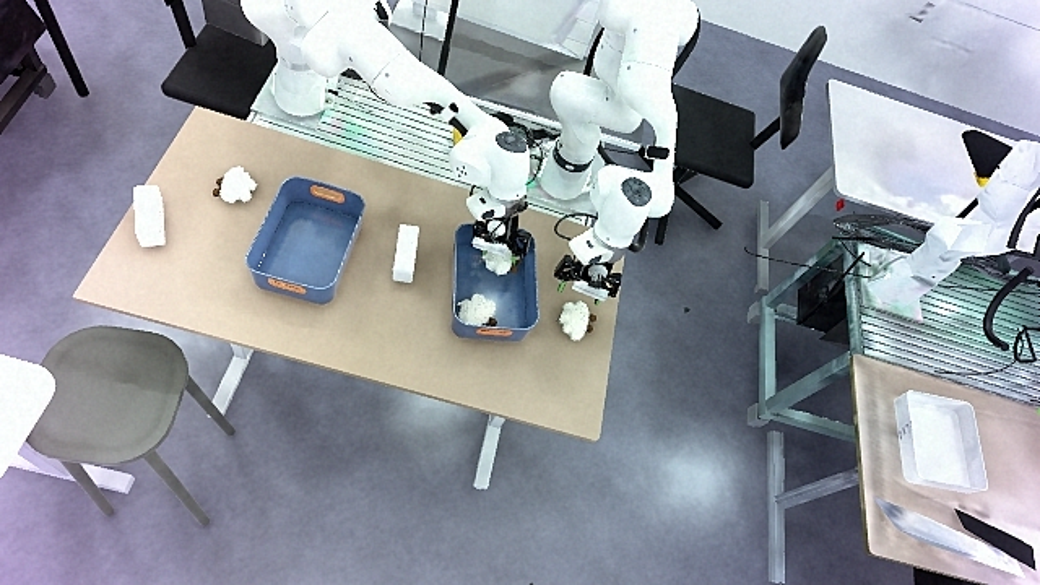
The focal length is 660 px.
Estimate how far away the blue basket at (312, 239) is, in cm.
161.4
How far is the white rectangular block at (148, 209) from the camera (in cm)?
153.6
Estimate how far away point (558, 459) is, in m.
2.414
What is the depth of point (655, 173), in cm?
145.3
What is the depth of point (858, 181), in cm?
236.7
